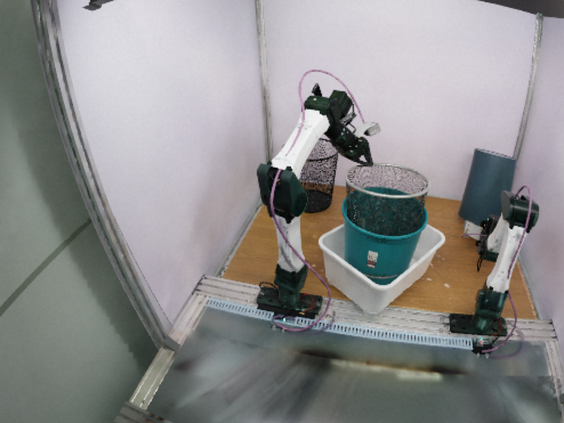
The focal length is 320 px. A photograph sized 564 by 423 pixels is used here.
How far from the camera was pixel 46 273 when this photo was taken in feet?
1.949

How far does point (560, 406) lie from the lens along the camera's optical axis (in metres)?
0.547

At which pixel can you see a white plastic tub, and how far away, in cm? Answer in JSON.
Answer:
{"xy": [354, 285], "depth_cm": 90.0}

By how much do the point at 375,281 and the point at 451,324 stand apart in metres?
0.286

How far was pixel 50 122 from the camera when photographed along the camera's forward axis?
0.565 meters

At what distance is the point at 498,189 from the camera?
106.0cm

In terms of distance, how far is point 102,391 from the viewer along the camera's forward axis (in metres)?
0.769

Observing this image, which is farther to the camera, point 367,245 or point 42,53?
point 367,245

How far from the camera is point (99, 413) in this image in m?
0.748

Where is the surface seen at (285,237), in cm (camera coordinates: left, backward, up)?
(-1.0, -80.0, -6.5)

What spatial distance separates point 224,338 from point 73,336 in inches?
16.89

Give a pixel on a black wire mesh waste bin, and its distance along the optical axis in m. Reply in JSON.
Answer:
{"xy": [314, 206], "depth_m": 1.410}

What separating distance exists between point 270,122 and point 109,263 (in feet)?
3.210

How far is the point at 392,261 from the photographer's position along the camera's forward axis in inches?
32.58

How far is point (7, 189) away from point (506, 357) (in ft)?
4.344

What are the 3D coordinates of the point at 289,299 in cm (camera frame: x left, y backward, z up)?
(-2.3, -92.8, -25.9)

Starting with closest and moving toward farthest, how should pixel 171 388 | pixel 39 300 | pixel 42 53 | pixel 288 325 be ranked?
pixel 42 53 < pixel 39 300 < pixel 171 388 < pixel 288 325

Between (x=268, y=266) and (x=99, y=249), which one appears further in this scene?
(x=268, y=266)

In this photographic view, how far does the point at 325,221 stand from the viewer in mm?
1321
